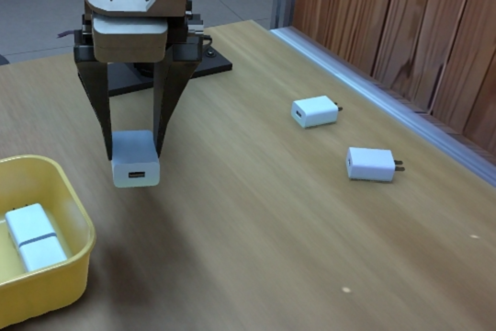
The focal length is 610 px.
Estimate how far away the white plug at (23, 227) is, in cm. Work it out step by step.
True size: about 3.8 cm
Edges: (10, 234), (46, 216)
Size in the image = sqrt((46 - 10)^2 + (234 - 216)^2) = 40 px
Distance = focal length * true size / size in the image = 610 * 3.8 / 40 = 58.0 cm
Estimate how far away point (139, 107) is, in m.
0.813
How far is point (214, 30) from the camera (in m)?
1.022
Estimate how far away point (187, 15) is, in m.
0.371
